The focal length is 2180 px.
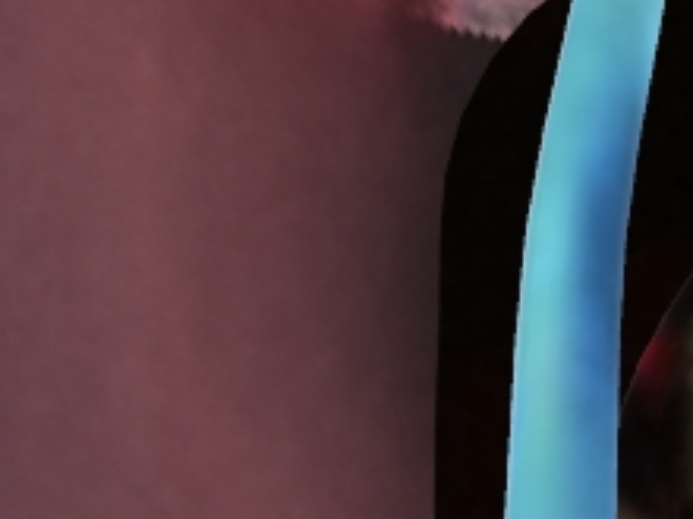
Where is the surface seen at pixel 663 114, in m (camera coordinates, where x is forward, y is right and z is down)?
(0.487, 0.071, -0.032)

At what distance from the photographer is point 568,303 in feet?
0.380

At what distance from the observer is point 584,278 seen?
11.7 centimetres

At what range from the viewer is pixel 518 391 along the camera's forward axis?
115 millimetres

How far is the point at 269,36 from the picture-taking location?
16.50 inches

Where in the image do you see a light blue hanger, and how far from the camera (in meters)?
(565, 268), 0.118 meters

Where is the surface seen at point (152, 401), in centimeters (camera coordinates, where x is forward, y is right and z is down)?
(36.4, -3.2, 2.3)

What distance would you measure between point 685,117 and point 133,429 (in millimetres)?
179

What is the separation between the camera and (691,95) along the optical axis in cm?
48.5

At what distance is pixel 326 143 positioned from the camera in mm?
450

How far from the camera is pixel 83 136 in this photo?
1.131 ft

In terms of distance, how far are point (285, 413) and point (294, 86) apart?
64mm

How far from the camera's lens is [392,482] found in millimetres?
483
